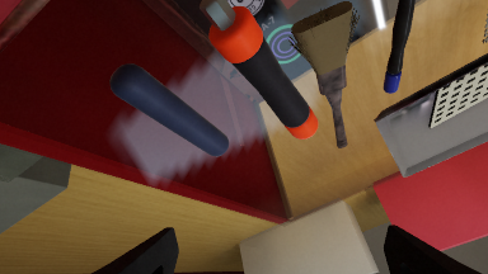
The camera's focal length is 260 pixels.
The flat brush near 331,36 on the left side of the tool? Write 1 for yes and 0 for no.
0

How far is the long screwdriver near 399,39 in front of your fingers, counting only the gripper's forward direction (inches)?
Something like 5.1in.

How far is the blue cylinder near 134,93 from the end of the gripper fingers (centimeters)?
It's 12.5cm.

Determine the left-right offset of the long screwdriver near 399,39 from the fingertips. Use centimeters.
I'd say 9.1cm to the right.

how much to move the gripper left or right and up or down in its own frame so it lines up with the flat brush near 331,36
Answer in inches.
Go 1.4in to the right and 2.9in up.

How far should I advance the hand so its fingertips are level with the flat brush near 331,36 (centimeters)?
Approximately 11.0cm.

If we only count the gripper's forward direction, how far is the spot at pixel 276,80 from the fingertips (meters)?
0.099m.

